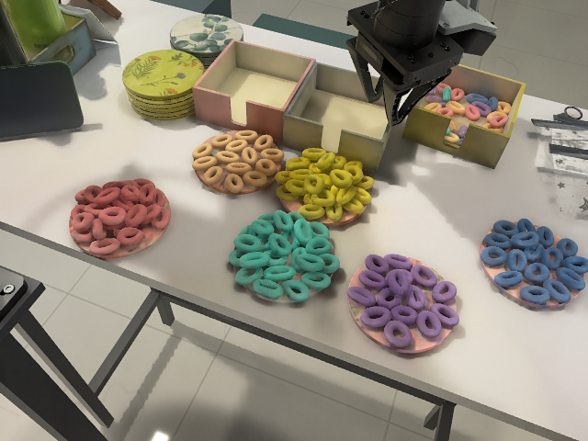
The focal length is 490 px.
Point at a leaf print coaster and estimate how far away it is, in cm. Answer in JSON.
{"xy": [209, 32], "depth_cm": 67.1}
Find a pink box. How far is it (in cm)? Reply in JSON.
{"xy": [266, 94], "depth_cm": 63.5}
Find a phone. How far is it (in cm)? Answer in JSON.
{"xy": [30, 107], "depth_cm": 56.5}
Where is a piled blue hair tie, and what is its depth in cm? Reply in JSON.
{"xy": [512, 279], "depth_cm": 46.4}
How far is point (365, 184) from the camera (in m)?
0.534
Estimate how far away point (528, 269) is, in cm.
47.3
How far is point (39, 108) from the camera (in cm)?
56.7
